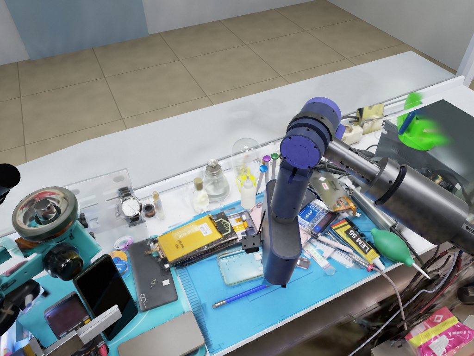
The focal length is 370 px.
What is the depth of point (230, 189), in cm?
95.9
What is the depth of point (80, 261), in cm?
59.3
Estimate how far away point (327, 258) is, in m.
0.803
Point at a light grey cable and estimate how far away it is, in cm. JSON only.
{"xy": [411, 300], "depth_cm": 89.0}
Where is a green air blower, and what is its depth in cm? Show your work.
Position in the image: (401, 254)
Opposite edges: (395, 261), (406, 245)
Apparent size = sqrt((406 - 395)**2 + (261 - 245)**2) = 19 px
Actual size ~ 4.1 cm
Distance from the camera = focal length * actual size / apparent size = 370 * 4.1 / 19 = 79.8 cm
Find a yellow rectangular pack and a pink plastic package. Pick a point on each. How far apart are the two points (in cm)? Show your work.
Yellow rectangular pack: at (183, 236), depth ~ 82.0 cm
Pink plastic package: at (449, 337), depth ~ 108.6 cm
Difference across the image ~ 81.7 cm
Depth difference = 108.6 - 82.0 = 26.6 cm
Total distance = sqrt(difference across the image**2 + depth difference**2) = sqrt(81.7**2 + 26.6**2) = 85.9 cm
